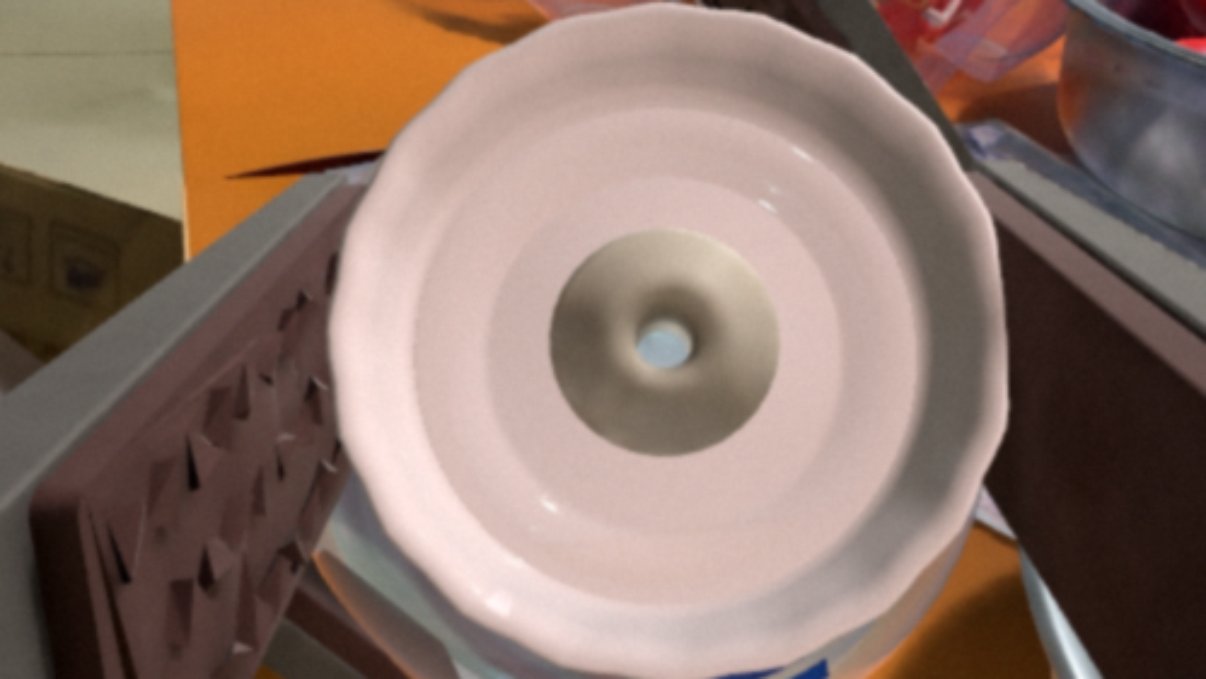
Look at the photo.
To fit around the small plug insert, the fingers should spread 17mm.
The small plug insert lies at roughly 84mm from the camera.
